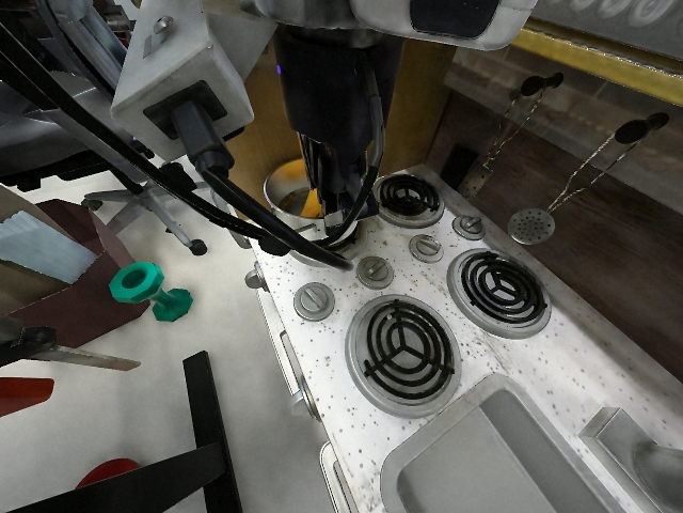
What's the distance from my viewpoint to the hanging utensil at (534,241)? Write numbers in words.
two hundred eighty-seven millimetres

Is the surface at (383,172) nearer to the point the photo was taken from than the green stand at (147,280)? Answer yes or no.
yes

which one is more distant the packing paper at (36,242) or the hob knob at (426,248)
the packing paper

